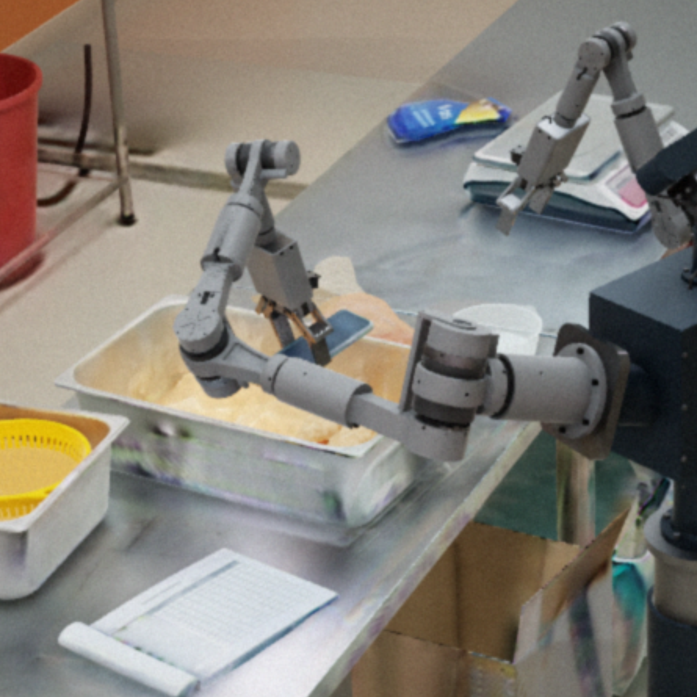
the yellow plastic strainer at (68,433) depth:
12.6 ft.
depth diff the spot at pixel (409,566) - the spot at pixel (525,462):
-4.1 ft.
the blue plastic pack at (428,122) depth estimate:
16.6 ft.
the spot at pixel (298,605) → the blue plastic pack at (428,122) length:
5.5 ft.
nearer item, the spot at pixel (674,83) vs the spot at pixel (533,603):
The spot at pixel (533,603).
